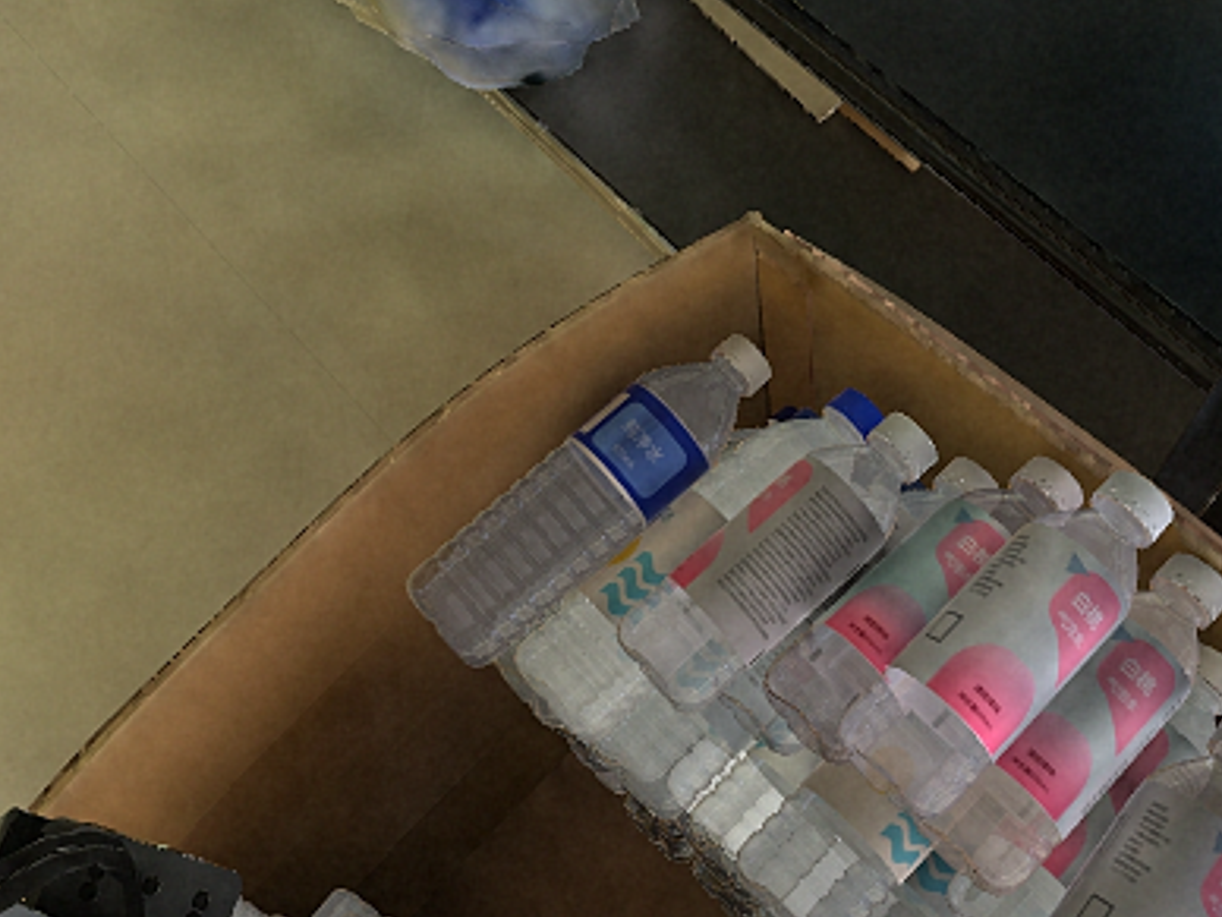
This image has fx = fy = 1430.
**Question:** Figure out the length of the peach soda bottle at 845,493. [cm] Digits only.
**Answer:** 17.2

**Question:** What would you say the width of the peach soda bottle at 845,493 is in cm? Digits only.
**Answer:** 5.5

